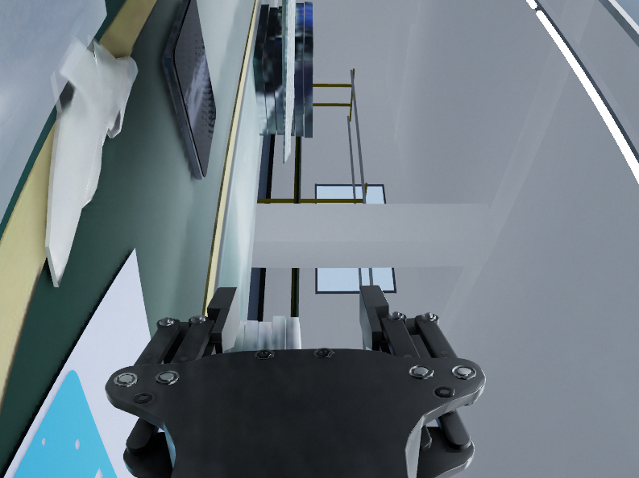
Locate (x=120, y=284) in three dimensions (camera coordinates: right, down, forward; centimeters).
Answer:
(-14.6, 3.6, 34.6)

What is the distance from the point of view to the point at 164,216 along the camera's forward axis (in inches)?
18.69

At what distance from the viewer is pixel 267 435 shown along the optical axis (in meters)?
0.093

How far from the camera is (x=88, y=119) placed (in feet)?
0.852

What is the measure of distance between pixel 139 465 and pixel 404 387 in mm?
68

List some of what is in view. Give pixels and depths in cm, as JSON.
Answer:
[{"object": "blue film", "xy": [45, 470], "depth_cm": 21.7}, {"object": "crumpled white scrap", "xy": [74, 142], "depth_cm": 24.8}, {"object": "black phone", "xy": [196, 115], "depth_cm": 53.5}]

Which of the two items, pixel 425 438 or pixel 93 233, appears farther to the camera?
pixel 93 233

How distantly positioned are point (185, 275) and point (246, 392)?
1.559 feet

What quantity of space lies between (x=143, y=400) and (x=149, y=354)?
0.099 feet

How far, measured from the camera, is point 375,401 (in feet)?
0.341

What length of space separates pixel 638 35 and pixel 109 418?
61.9cm

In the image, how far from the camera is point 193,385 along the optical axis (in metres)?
0.110

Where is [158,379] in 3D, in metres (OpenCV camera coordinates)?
(-0.038, 0.034, 0.112)

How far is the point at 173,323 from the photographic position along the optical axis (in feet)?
0.497

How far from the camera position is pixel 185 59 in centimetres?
47.4

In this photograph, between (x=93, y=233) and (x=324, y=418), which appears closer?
(x=324, y=418)

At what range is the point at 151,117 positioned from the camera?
1.371ft

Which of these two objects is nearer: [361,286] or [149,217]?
[361,286]
